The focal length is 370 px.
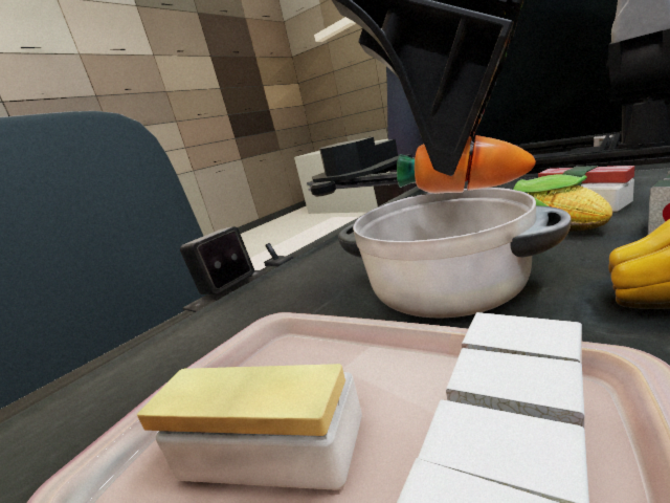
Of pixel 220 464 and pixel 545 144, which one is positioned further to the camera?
pixel 545 144

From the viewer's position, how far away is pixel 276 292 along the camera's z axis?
0.31 meters

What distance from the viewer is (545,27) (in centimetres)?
60.0

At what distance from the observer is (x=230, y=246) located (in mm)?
340

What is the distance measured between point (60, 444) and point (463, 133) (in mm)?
266

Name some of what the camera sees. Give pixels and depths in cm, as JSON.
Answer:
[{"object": "white rectangular block", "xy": [497, 436], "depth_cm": 9.0}, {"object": "white pot", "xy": [463, 277], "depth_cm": 19.4}, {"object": "orange carrot", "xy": [415, 169], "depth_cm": 22.7}, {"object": "yellow slab", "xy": [221, 396], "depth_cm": 14.0}]

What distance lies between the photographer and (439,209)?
0.29m

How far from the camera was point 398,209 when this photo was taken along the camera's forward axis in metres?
0.29

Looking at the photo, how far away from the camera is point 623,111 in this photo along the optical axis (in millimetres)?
457

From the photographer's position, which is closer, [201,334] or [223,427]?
[223,427]

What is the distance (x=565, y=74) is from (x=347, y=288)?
612 millimetres

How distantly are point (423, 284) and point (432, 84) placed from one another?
4.53 inches

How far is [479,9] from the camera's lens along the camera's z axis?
19.7 centimetres

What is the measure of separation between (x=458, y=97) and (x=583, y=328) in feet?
0.46

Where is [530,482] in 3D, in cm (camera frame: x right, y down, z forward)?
(4.3, 5.1, 7.8)

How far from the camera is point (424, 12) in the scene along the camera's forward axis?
19.3 cm

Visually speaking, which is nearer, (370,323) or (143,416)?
(143,416)

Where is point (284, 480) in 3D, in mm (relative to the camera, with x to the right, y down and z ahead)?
(-18, 81, 131)
